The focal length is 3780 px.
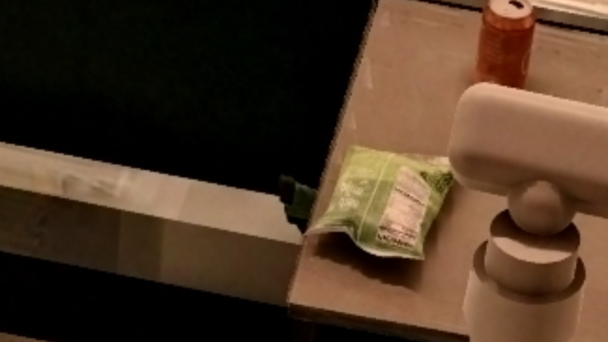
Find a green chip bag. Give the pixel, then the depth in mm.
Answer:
[384,206], 4413 mm

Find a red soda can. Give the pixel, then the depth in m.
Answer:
[500, 47], 4.644 m

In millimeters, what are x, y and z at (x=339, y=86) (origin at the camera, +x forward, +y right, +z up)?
(5152, 48, 115)

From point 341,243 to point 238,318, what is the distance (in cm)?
100.7

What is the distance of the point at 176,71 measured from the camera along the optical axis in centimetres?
519.2

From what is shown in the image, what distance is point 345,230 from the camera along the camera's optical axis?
14.424 ft

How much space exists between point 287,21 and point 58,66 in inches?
13.51

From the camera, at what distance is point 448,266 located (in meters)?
4.427

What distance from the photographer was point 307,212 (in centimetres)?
452.3

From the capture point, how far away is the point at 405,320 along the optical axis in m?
4.341

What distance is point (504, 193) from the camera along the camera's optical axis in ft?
12.649

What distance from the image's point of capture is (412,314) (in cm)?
435.0

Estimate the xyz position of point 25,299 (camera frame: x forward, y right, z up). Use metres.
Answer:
(5.491, -0.405, -0.188)

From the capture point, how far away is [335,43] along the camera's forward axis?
5.111 meters

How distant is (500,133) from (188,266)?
4.808 feet

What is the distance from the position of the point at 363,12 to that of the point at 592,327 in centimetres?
85.1
